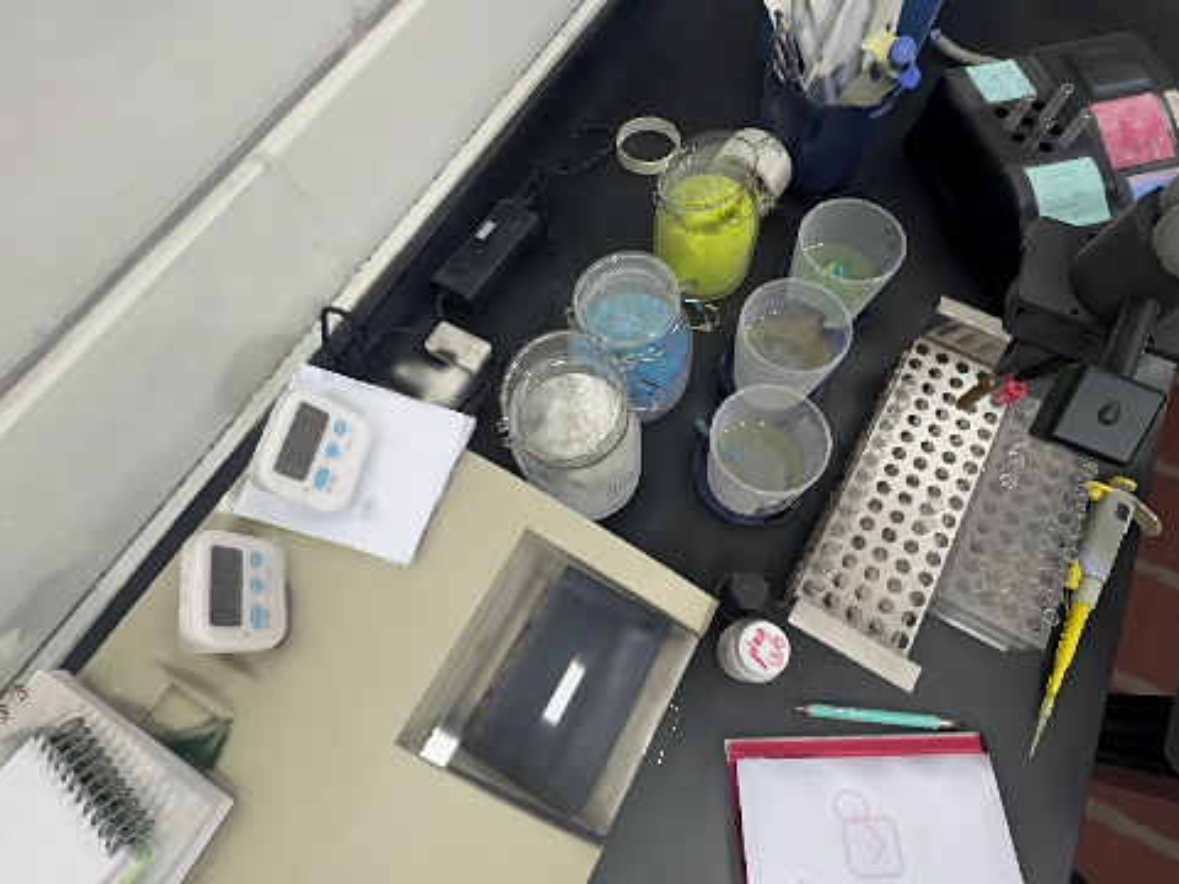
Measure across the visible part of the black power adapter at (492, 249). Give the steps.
Real size ≈ 13.7 cm
Endpoints: (451, 299), (526, 209)
Size in pixels = √((526 - 451)² + (299 - 209)²) = 117 px
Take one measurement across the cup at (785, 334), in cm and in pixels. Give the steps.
Real size ≈ 10.3 cm
Endpoints: (737, 331), (851, 340)
Size in pixels = √((851 - 737)² + (340 - 331)²) = 114 px
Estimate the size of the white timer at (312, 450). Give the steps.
Real size ≈ 6.5 cm
Endpoints: (291, 500), (333, 401)
Size in pixels = √((333 - 291)² + (500 - 401)²) = 108 px
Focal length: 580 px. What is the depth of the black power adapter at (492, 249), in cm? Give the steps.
Depth = focal length · real size / size in pixels = 580 · 13.7 / 117 = 67.9 cm
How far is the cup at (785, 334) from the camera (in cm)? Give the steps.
Depth = focal length · real size / size in pixels = 580 · 10.3 / 114 = 52.4 cm
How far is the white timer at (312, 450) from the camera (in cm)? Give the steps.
Depth = focal length · real size / size in pixels = 580 · 6.5 / 108 = 34.9 cm
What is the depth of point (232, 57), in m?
0.387
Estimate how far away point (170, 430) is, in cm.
46.8
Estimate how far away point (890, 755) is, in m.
0.468
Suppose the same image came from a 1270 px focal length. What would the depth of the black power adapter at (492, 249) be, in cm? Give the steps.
Depth = focal length · real size / size in pixels = 1270 · 13.7 / 117 = 148.7 cm
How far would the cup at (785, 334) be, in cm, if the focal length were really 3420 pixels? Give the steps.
Depth = focal length · real size / size in pixels = 3420 · 10.3 / 114 = 309.0 cm
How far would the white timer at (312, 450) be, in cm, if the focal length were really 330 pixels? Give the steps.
Depth = focal length · real size / size in pixels = 330 · 6.5 / 108 = 19.9 cm
